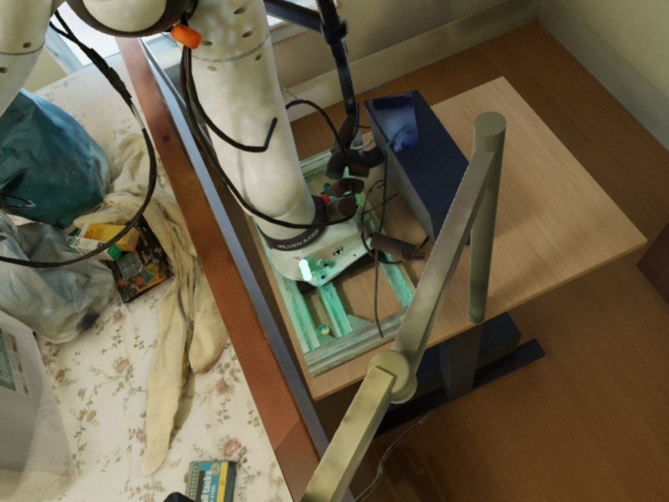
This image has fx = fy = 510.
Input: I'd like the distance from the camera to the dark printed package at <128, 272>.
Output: I'd estimate 1.217 m.
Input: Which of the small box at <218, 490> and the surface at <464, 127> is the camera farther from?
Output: The more distant is the surface at <464, 127>.
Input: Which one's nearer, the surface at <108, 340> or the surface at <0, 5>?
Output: The surface at <0, 5> is nearer the lens.
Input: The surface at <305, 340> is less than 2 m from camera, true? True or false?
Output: True
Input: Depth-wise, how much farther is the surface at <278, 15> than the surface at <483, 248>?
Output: Something like 0.271 m.
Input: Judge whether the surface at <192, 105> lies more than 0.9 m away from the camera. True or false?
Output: True
